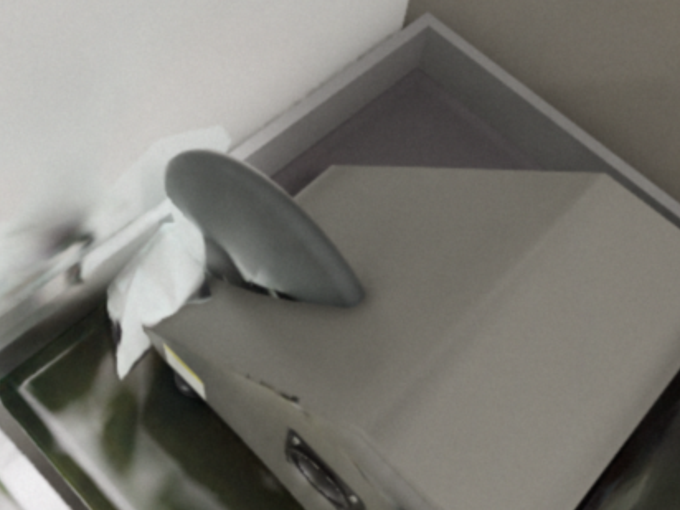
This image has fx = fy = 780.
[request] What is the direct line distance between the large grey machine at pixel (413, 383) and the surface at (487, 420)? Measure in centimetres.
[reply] about 5 centimetres
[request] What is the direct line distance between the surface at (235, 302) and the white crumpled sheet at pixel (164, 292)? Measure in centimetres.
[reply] about 12 centimetres
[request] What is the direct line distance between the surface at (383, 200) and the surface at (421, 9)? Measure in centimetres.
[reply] about 44 centimetres
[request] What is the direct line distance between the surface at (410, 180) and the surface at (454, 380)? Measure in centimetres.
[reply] about 30 centimetres
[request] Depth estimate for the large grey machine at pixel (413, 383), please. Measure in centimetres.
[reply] about 52 centimetres
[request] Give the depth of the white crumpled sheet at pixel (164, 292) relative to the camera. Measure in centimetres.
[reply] about 83 centimetres
